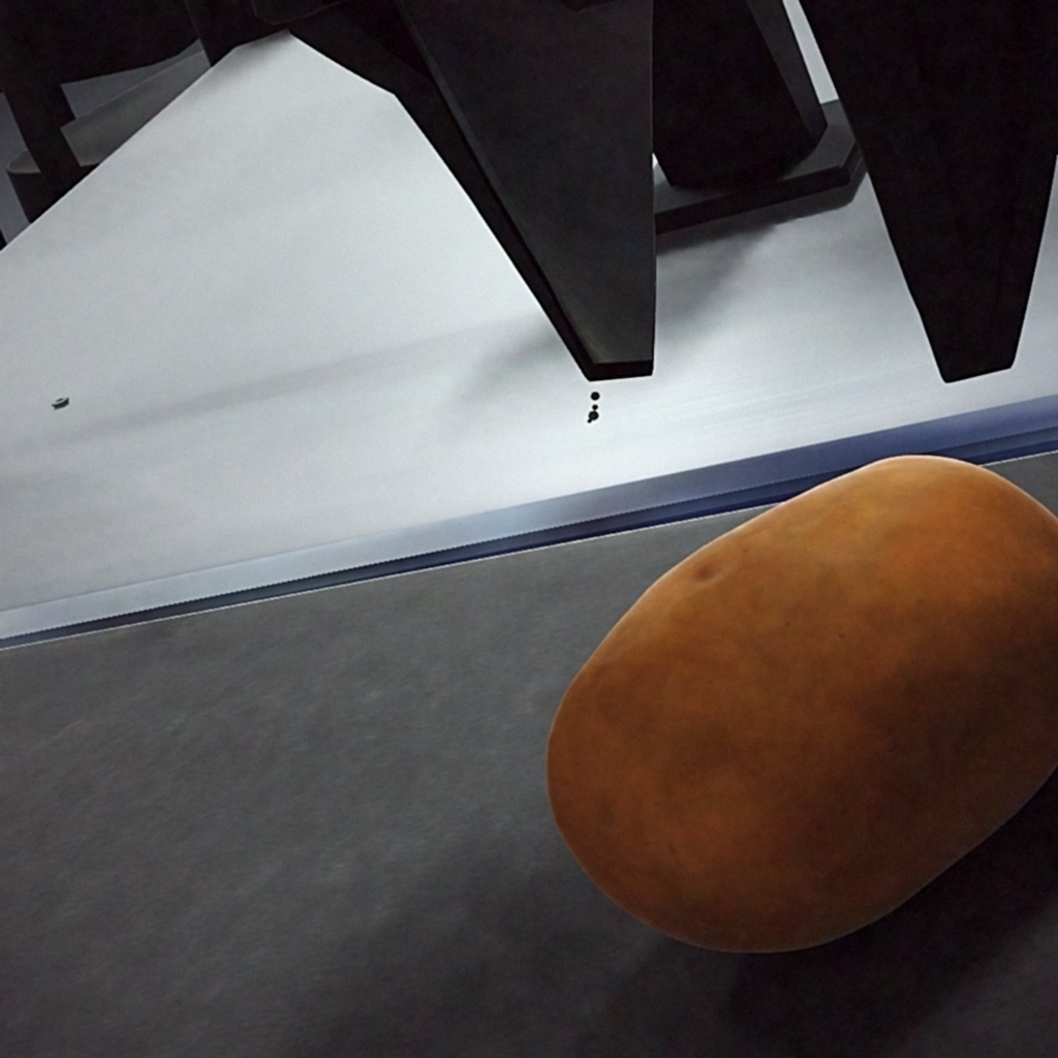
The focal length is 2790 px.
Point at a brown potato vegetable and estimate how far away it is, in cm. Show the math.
Location: (722, 745)
Endpoints: (704, 545), (952, 863)
Apparent size = √((952 - 704)² + (863 - 545)²) = 403 px
Real size ≈ 5.7 cm
Depth = focal length × real size / apparent size = 2790 × 5.7 / 403 = 39.5 cm
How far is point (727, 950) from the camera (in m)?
0.392
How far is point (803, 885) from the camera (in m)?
0.376
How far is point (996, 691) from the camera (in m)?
0.388
